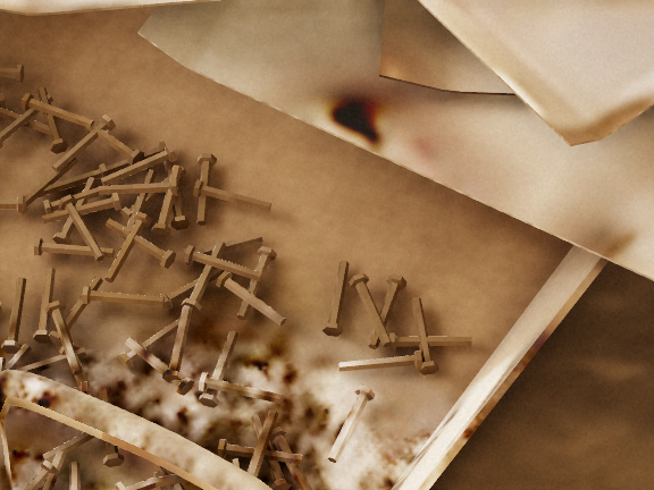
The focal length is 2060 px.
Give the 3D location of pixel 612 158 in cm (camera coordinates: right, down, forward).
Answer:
(5.3, -1.6, 38.1)

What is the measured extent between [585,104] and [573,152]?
0.76 inches

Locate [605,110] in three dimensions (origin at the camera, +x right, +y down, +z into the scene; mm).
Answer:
(49, -24, 364)

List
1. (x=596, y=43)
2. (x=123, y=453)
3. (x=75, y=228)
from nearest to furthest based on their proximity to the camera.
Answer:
(x=596, y=43) → (x=123, y=453) → (x=75, y=228)

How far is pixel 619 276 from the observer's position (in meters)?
0.417

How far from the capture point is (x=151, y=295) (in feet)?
1.358

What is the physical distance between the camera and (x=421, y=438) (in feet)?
1.295

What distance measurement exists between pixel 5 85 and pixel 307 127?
6.6cm

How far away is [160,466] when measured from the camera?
38.9 centimetres

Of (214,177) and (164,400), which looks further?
(214,177)

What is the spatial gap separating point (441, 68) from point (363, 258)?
0.049 metres

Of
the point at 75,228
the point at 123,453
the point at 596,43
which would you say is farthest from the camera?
the point at 75,228

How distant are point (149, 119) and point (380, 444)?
91 mm

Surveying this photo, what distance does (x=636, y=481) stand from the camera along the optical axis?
0.391 metres

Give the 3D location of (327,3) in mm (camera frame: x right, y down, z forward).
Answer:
(0, -47, 403)

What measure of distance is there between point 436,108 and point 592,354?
0.197 feet

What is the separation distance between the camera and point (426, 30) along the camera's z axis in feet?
1.282

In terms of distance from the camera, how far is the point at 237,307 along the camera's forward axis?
412mm

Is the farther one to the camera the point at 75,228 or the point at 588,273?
the point at 75,228

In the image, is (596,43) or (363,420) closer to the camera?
(596,43)

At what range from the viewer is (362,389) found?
0.395m

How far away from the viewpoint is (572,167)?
38.0 cm

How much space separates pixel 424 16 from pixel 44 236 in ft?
0.302
